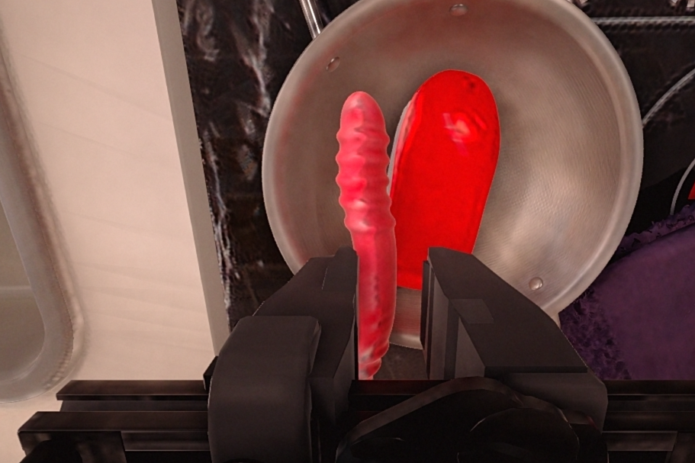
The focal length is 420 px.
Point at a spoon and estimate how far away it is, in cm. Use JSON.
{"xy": [377, 295], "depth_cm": 10.3}
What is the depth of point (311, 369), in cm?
5.2
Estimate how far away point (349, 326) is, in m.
0.06
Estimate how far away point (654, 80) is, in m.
0.13
